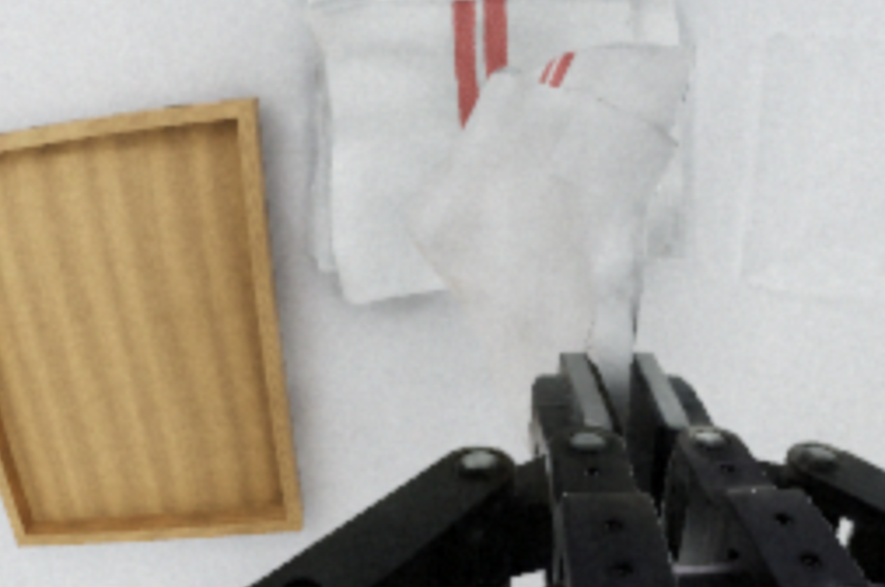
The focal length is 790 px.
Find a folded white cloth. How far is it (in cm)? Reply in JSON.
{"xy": [568, 148], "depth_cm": 18.6}
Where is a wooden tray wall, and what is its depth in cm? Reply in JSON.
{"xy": [68, 127], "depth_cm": 33.2}
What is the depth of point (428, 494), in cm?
11.2
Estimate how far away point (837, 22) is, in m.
0.37
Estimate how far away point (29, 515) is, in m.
0.44
